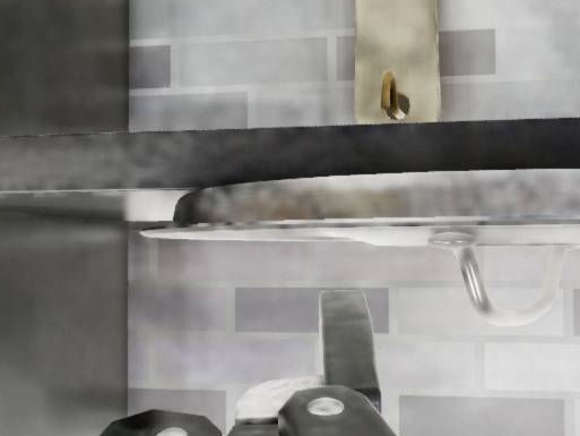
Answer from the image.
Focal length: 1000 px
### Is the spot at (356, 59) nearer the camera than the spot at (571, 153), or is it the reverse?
the spot at (571, 153)

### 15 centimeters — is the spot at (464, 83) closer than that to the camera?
nope

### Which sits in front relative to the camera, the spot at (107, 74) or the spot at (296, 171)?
the spot at (296, 171)

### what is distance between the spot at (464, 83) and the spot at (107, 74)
9.6 centimeters

